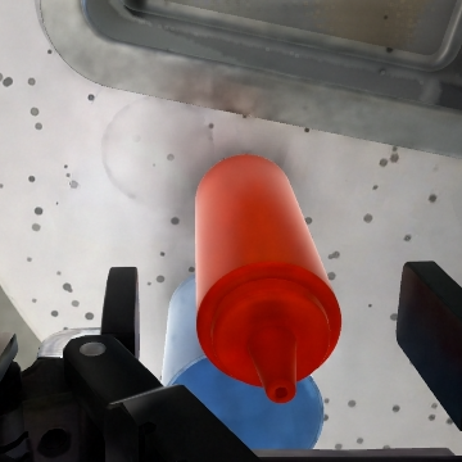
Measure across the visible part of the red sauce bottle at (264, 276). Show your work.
True size ≈ 3.4 cm
Edge pixels: (196, 304), (318, 255)
Size in the image = √((318 − 196)² + (304 − 255)²) = 131 px
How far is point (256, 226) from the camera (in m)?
0.177
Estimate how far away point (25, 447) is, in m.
0.118
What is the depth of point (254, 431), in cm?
22.4
